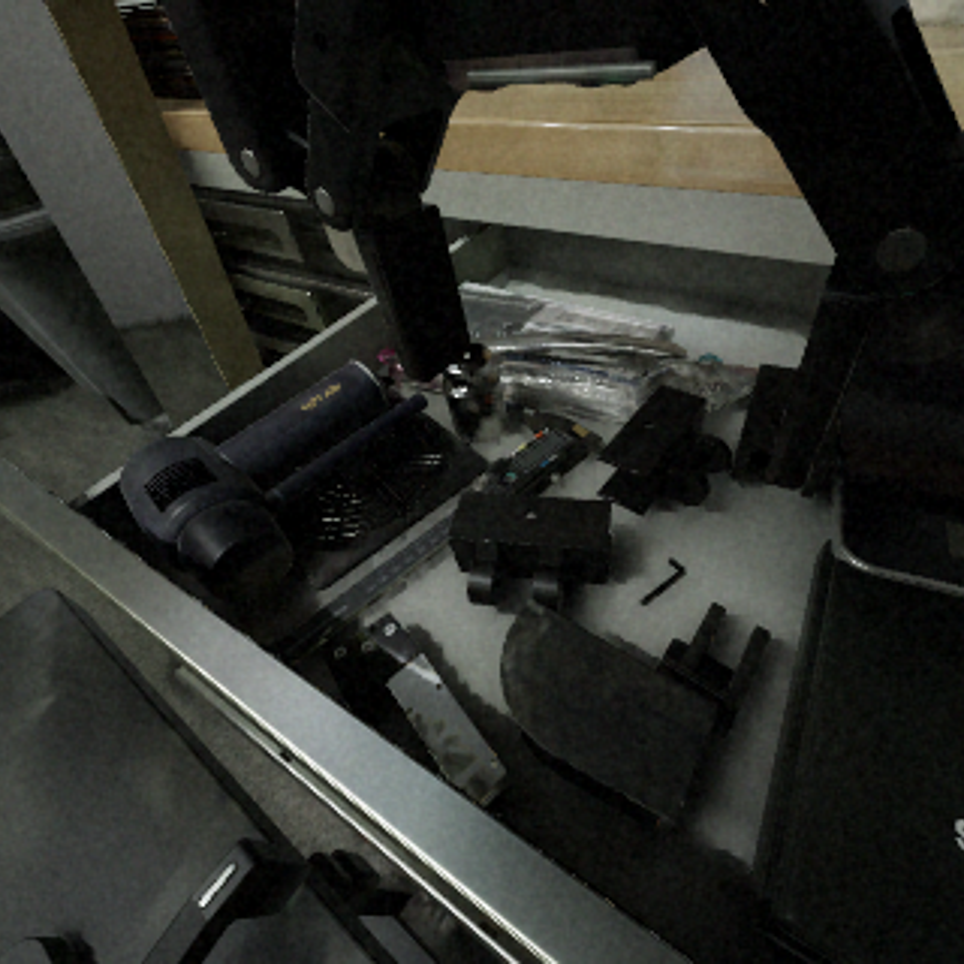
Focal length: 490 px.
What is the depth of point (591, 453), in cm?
31.7
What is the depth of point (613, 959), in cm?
10.6
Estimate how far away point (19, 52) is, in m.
0.489
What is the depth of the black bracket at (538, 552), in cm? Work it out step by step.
Actual size ≈ 8.0 cm
Edge pixels: (449, 547), (608, 557)
Size in the image = √((608 - 449)² + (557 - 547)²) = 159 px
Depth = focal length × actual size / size in the image = 490 × 8.0 / 159 = 24.7 cm
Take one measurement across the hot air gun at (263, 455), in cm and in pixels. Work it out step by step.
Actual size ≈ 15.5 cm
Edge pixels: (166, 560), (352, 361)
Size in the image = √((352 - 166)² + (560 - 361)²) = 272 px
